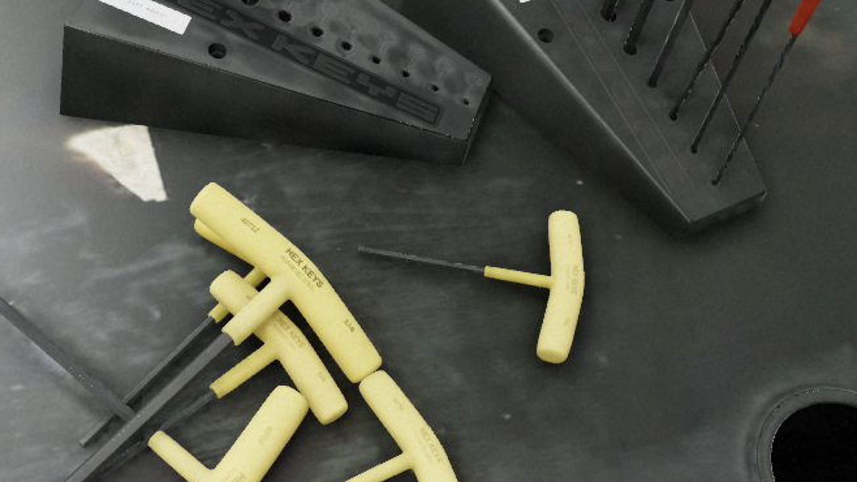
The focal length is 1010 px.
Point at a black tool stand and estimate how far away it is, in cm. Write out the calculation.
Pixel: (205, 70)
Edges: (67, 18), (485, 70)
Span in pixels = sqrt((485 - 67)^2 + (70 - 18)^2) = 421 px
Real span ≈ 20.5 cm
Depth = focal length * real span / span in pixels = 1010 * 20.5 / 421 = 49.2 cm
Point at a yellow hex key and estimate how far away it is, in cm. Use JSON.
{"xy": [291, 347], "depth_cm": 42.0}
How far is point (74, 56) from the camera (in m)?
0.471
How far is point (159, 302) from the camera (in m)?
0.444
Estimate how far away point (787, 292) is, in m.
0.482
